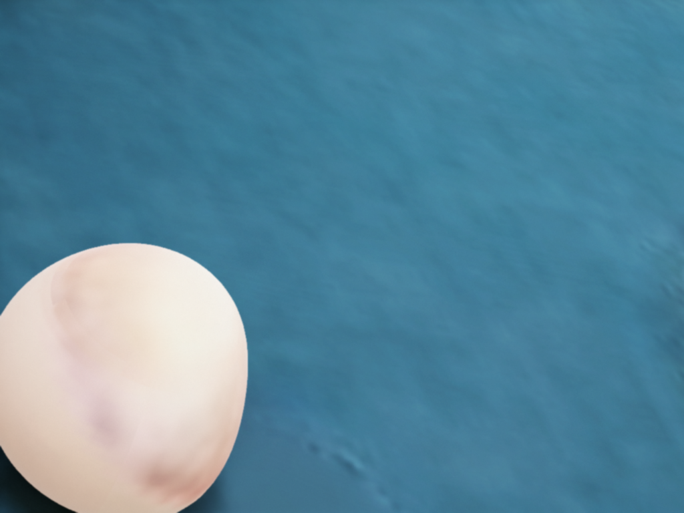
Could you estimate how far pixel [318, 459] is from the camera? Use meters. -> approximately 0.601 m
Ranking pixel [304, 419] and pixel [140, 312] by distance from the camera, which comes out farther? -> pixel [304, 419]
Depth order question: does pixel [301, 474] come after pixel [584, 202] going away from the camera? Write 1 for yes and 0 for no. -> 0
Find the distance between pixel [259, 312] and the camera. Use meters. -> approximately 0.637 m
